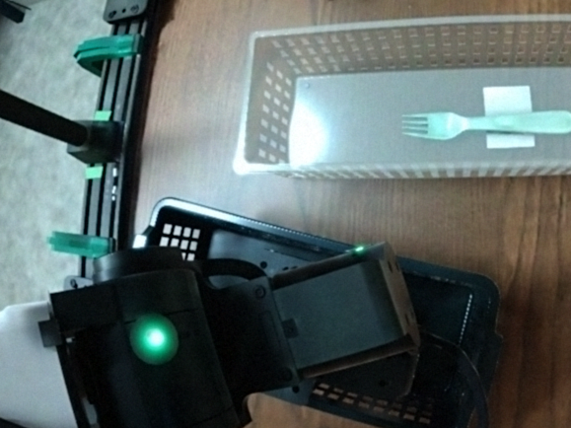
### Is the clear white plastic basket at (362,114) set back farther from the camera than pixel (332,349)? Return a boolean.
true

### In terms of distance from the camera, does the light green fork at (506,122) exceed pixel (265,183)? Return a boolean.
false

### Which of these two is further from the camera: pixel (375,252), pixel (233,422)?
The more distant is pixel (375,252).

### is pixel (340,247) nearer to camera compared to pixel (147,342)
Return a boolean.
false

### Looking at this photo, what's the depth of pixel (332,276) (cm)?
Its depth is about 20.5 cm.

